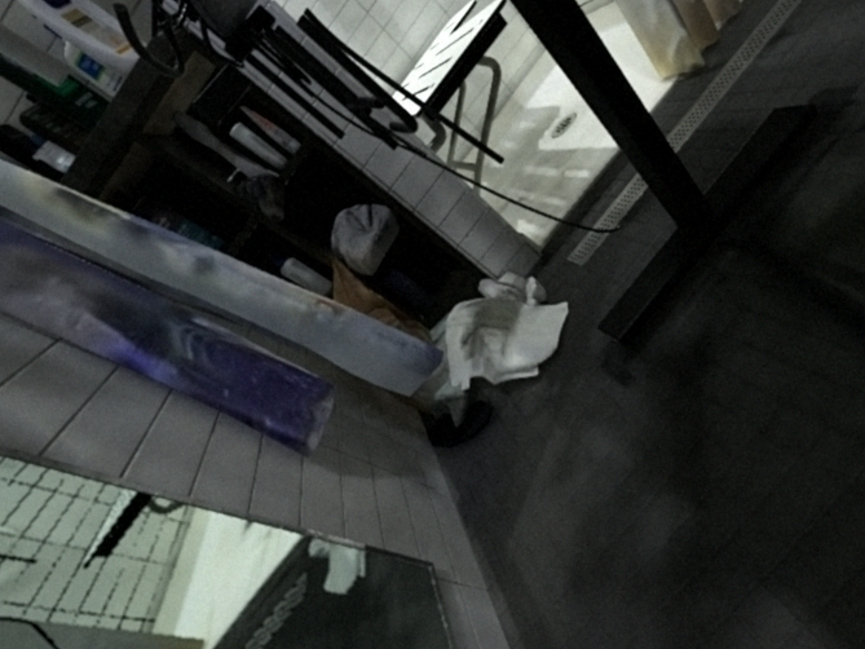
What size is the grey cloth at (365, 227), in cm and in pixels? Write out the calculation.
True size ≈ 15.9 cm
Opposite edges: (346, 261), (379, 205)
Size in the image = √((379 − 346)² + (261 − 205)²) = 65 px
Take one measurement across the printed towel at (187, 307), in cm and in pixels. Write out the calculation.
True size ≈ 21.2 cm
Opposite edges: (154, 379), (214, 251)
Size in the image = √((214 − 154)² + (379 − 251)²) = 141 px
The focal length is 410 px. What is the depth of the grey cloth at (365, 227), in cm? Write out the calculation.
Distance from the camera = focal length × true size ÷ size in the image = 410 × 15.9 ÷ 65 = 100.3 cm
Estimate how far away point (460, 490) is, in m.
0.930
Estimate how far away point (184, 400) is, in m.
0.628
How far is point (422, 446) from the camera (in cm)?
104.8
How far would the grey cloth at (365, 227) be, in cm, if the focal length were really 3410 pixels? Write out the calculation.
Distance from the camera = focal length × true size ÷ size in the image = 3410 × 15.9 ÷ 65 = 834.1 cm
